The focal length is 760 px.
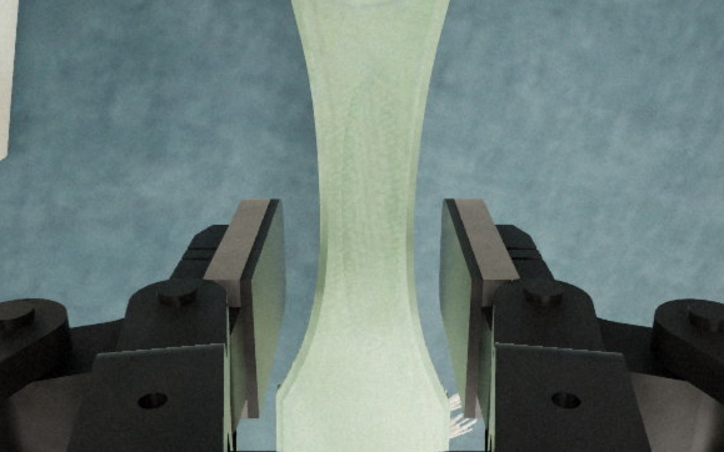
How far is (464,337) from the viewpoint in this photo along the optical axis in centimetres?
10.9

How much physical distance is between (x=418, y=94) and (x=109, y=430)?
0.086 m

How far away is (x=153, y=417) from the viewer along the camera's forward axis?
0.063 meters

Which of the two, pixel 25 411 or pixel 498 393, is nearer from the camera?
pixel 498 393

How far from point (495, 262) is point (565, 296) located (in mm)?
14

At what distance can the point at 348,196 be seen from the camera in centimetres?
13.6

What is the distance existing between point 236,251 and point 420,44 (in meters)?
0.048

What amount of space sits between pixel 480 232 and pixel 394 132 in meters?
0.026

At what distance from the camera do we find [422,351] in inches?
5.68

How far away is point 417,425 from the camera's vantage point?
14.8 cm

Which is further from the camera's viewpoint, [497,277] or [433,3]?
[433,3]

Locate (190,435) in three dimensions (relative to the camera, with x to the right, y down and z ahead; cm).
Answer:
(-1.4, 1.7, 6.1)

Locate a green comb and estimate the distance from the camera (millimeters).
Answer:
(375, 117), 132 millimeters

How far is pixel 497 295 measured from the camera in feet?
0.314

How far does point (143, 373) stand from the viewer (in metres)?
0.069

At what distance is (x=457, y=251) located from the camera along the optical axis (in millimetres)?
117

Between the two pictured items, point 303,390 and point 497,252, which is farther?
point 303,390

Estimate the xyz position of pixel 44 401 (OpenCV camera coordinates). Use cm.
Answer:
(-3.6, 2.0, 8.8)
